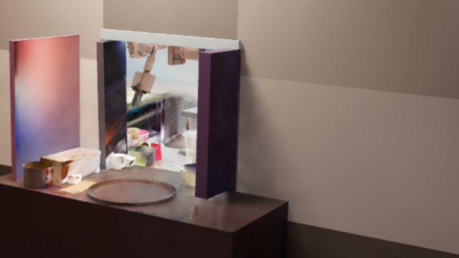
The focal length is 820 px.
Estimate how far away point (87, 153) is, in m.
4.150
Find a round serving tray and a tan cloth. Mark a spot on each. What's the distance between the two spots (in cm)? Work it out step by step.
Round serving tray: at (116, 192), depth: about 378.7 cm
Tan cloth: at (77, 186), depth: about 384.7 cm
Gap across the image: about 19.2 cm
Depth gap = 384.7 - 378.7 = 6.0 cm
Distance = sqrt(gap across the image^2 + depth gap^2) = sqrt(19.2^2 + 6.0^2) = 20.1 cm
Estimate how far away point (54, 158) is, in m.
4.033
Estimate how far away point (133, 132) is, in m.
4.599
